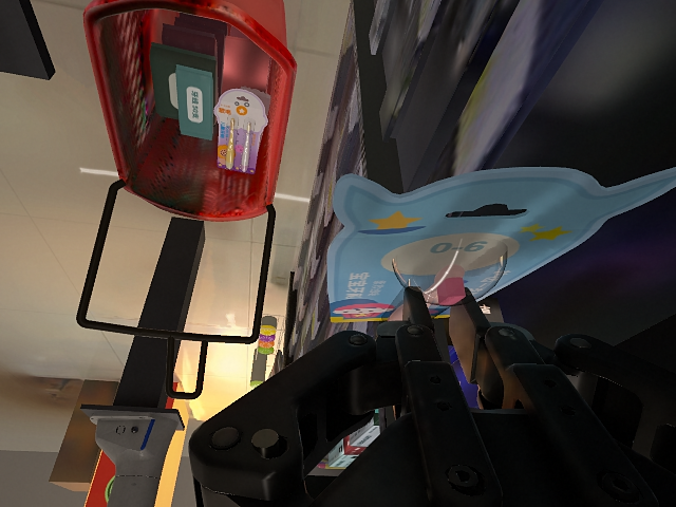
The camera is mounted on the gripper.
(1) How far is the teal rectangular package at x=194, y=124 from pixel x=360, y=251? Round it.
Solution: 34 inches
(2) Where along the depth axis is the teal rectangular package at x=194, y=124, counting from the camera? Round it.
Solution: 35 inches
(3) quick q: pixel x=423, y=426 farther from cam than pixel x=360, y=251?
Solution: nope
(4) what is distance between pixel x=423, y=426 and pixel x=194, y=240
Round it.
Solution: 57 inches
